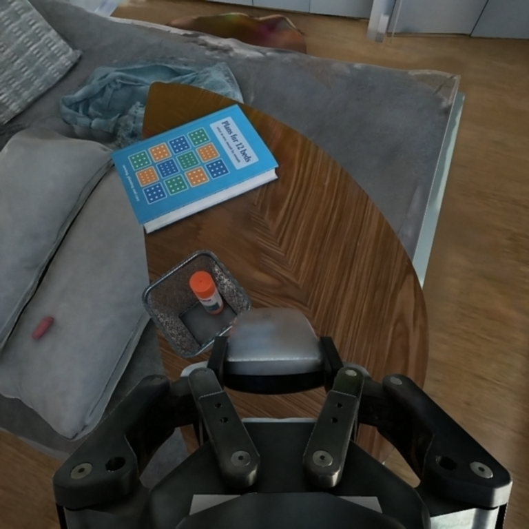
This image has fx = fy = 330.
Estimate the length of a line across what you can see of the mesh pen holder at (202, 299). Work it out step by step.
Actual size ≈ 9.9 cm
Edge pixels: (160, 330), (234, 278)
Size in the image = √((234 − 160)² + (330 − 278)²) = 90 px
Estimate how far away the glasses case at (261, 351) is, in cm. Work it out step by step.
Actual size ≈ 5.3 cm
Edge pixels: (225, 351), (322, 351)
Size in the image = 322 − 225 = 97 px
Depth = focal length × actual size ÷ size in the image = 330 × 5.3 ÷ 97 = 18.0 cm
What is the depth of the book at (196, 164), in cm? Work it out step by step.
Actual size ≈ 23.4 cm
Edge pixels: (127, 194), (260, 137)
Size in the image = √((260 − 127)² + (194 − 137)²) = 145 px
Depth = focal length × actual size ÷ size in the image = 330 × 23.4 ÷ 145 = 53.3 cm
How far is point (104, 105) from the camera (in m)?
1.276
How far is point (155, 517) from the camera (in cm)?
9.2
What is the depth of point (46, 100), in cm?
134.2
